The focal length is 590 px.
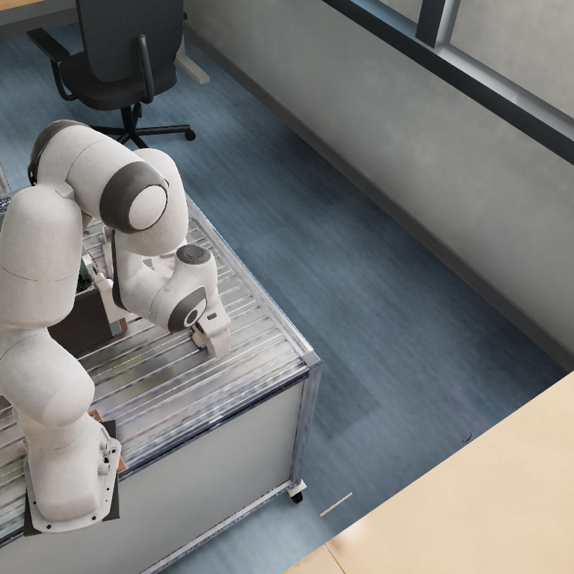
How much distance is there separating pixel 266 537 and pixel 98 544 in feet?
2.18

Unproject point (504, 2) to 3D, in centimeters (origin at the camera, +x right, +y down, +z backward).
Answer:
(70.5, -92.0, -190.4)

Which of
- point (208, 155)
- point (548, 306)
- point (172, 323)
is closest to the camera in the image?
point (172, 323)

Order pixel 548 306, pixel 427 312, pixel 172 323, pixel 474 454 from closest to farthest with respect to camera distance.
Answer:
1. pixel 172 323
2. pixel 474 454
3. pixel 548 306
4. pixel 427 312

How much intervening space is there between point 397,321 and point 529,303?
53.2 centimetres

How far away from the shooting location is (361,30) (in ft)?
8.26

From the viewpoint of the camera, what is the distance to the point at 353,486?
2018 millimetres

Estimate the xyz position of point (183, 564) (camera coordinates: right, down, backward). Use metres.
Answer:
(-0.323, 0.867, -1.837)

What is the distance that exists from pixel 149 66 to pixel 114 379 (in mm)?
1679

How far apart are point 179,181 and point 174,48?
6.394 ft

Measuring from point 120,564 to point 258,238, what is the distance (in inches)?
61.85

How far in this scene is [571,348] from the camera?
2.30 m

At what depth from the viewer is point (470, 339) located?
2433mm

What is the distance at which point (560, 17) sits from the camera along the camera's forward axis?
177.1cm

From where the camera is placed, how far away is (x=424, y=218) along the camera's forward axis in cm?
270.8

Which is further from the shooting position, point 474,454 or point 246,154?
point 246,154

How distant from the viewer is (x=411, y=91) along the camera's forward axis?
242.6 centimetres

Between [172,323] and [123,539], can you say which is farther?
[123,539]

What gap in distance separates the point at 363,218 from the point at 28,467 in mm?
2070

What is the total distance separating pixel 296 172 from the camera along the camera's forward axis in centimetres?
307.8

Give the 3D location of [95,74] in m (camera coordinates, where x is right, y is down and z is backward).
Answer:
(-0.799, -0.886, -2.453)

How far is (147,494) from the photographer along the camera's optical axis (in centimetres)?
136.2

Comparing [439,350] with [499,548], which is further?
[439,350]
